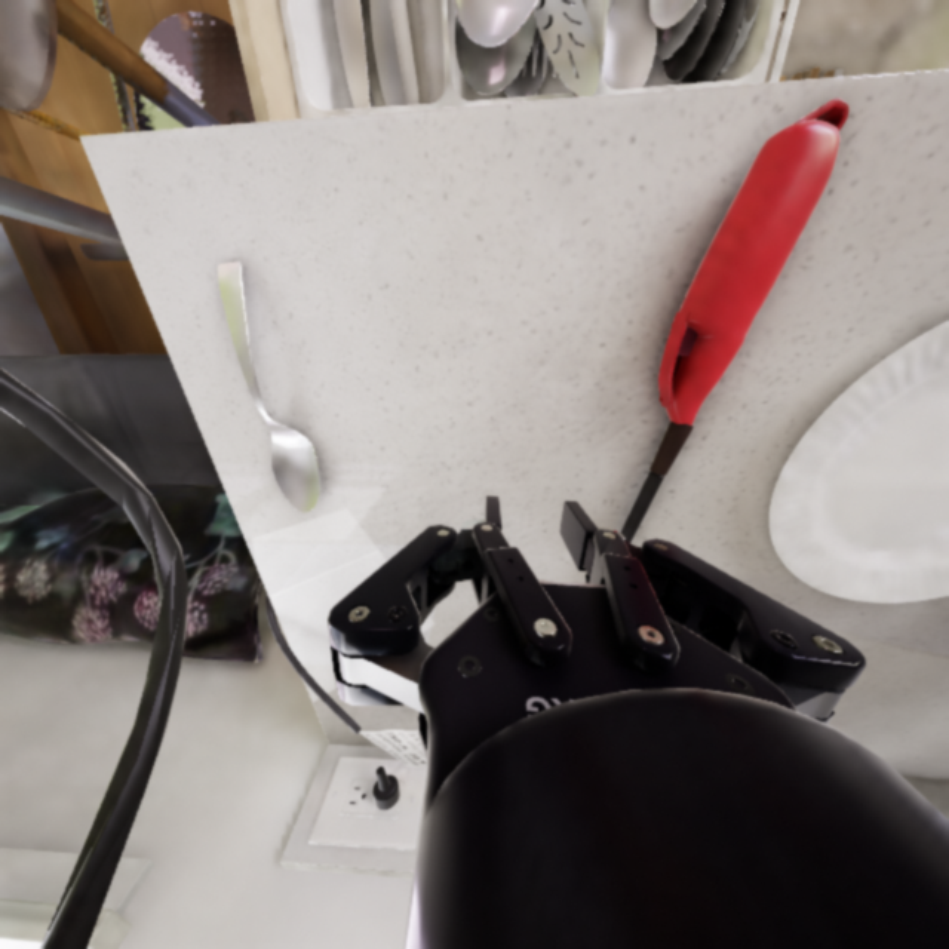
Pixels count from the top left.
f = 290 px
distance gripper fingertips→the spoon located at (286,447)?
=> 8 inches
Which of the spot at (270,95) and the red lighter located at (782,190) is closer to the fingertips of the robot arm?
=> the red lighter
The gripper should point straight at the spot at (555,365). How far must it move in each in-plane direction?
=> right: 1 inch, up: 3 inches
Is the fingertip distance to the spot at (656,106) shorter than 3.7 inches?
=> no
How far forward, along the gripper's axis, is the spot at (555,365) from the tips of the jaws?
=> 2 inches
